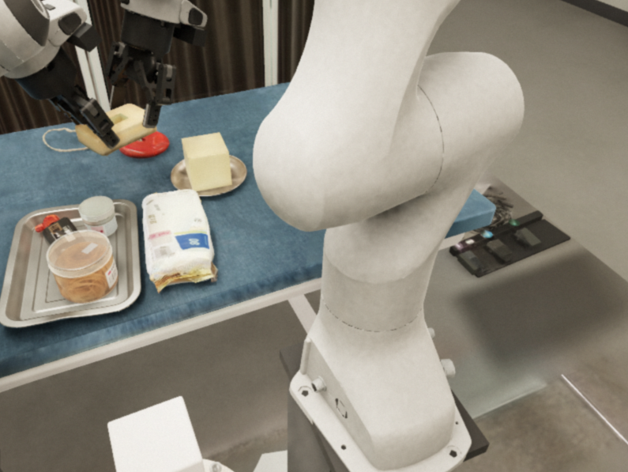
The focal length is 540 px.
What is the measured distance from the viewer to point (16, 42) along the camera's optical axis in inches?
21.55

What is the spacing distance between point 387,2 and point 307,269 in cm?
52.3

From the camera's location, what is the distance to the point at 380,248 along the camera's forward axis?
49.3 centimetres

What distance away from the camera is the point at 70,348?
71.5 cm

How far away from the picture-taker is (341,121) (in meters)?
0.367

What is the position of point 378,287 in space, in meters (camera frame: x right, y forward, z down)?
(0.060, 0.499, 0.047)

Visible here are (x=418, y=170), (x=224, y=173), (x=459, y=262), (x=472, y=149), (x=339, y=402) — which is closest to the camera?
(x=418, y=170)

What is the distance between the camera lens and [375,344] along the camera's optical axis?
551 millimetres

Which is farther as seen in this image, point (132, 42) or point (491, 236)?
point (491, 236)

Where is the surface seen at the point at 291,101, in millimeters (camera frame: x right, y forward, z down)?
(-16, 385, -97)

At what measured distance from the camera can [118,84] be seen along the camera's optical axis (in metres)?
0.863

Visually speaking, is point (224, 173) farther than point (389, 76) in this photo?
Yes

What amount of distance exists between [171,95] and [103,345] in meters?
0.379

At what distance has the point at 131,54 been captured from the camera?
2.701 feet

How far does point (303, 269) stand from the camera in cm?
82.2

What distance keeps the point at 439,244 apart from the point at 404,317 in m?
0.087

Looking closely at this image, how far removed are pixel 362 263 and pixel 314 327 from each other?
140 mm
